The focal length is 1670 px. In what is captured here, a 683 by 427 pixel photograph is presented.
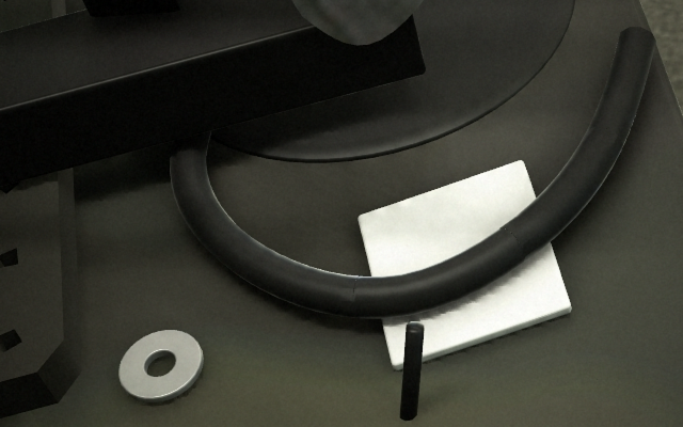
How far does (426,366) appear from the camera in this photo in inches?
13.80

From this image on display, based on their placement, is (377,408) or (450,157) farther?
(450,157)

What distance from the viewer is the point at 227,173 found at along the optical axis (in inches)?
15.93

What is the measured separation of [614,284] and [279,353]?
73mm

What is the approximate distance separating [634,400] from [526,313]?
0.031m

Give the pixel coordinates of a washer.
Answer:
(136, 373)

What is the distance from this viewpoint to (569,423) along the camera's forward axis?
1.091ft

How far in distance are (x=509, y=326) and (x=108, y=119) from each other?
107mm

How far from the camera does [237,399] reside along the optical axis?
1.168 feet

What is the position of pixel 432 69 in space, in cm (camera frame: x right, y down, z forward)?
(2.2, -3.5, 40.9)

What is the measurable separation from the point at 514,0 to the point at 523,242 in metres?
0.090

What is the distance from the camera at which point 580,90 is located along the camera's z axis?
397 mm

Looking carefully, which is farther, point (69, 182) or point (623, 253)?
point (69, 182)

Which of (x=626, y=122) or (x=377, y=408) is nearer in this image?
(x=377, y=408)

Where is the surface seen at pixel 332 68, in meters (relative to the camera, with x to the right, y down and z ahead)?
(-0.002, -0.033, 0.387)

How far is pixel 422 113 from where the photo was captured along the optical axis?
399mm

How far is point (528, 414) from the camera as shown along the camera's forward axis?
336mm

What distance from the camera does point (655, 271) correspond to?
0.354m
